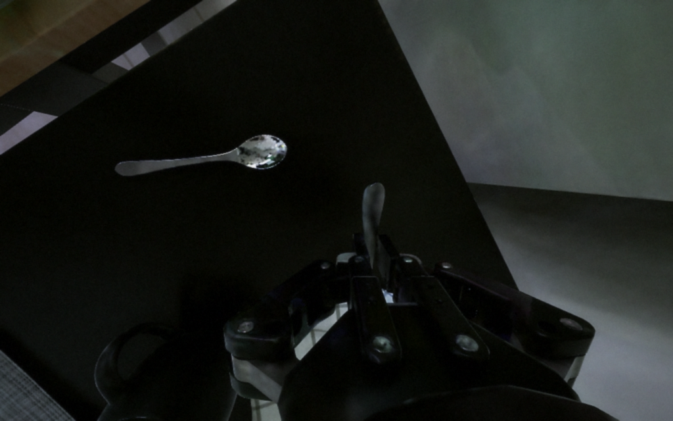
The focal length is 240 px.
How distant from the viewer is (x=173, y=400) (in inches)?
7.48

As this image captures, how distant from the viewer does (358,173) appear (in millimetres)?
268

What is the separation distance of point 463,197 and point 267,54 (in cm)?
26.7

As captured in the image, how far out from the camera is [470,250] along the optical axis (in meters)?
0.298

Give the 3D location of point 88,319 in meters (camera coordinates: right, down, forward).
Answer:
(-0.282, 0.124, 0.268)

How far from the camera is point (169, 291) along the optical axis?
0.890 ft

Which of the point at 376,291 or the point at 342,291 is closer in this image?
the point at 376,291

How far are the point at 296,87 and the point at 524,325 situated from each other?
0.258 meters

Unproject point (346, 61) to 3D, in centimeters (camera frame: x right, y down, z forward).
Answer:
(1.0, -15.5, 24.6)

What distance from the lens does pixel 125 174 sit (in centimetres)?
24.0

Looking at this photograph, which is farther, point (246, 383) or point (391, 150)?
point (391, 150)

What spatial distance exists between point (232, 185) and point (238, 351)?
21.0 centimetres

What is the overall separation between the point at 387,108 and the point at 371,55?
0.183ft

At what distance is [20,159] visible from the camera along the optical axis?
234mm

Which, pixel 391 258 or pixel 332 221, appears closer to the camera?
pixel 391 258

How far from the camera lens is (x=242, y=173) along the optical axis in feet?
0.840

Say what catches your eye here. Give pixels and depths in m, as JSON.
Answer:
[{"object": "spoon", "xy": [255, 150], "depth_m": 0.252}]

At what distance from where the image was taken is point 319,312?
0.119m
